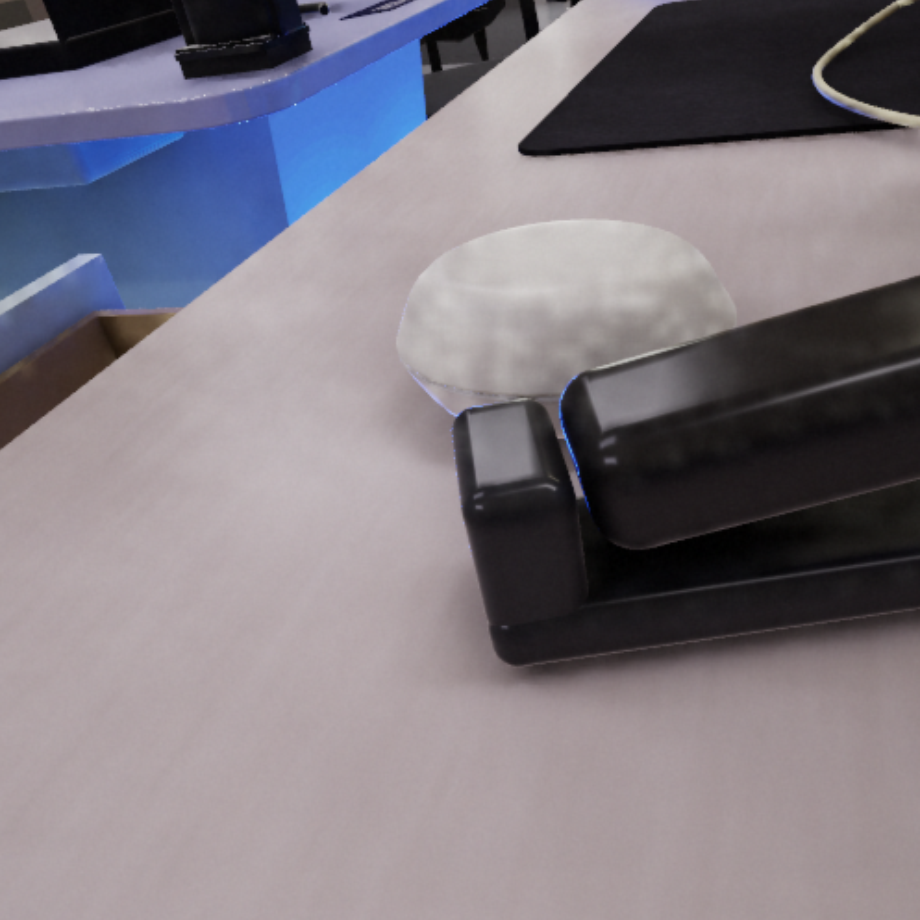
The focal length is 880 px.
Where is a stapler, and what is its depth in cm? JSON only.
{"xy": [763, 460], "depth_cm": 8.6}
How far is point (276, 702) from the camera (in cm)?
10.2
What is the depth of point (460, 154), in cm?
29.9
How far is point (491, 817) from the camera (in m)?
0.09
